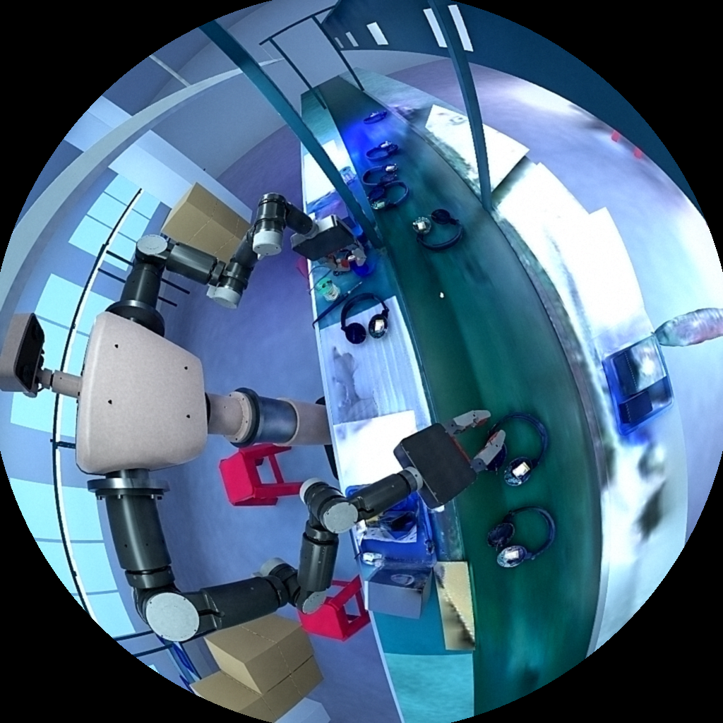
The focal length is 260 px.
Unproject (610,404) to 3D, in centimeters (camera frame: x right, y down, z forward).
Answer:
(67.0, 11.7, 45.2)

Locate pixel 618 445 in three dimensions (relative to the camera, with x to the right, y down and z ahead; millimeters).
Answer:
(688, 226, 413)

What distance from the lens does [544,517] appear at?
467 mm

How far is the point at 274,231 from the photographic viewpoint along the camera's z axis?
0.422m

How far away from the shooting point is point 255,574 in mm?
372

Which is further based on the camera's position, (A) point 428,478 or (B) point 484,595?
(B) point 484,595

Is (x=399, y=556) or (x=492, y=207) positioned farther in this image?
(x=492, y=207)

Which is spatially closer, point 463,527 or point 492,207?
point 463,527

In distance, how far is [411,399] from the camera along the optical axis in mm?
713

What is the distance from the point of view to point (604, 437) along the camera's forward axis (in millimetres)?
442

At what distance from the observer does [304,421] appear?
757 mm

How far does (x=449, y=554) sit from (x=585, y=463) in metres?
0.446

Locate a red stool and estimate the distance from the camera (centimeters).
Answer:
(237, 477), 132.7 centimeters

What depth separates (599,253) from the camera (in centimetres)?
52.7

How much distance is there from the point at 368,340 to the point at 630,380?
0.786 meters

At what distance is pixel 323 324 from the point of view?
0.919 metres

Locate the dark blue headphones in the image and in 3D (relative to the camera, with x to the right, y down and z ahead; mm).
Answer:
[378,205], at (73, -658, 942)

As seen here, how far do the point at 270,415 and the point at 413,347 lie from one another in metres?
0.450

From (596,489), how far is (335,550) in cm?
67.6
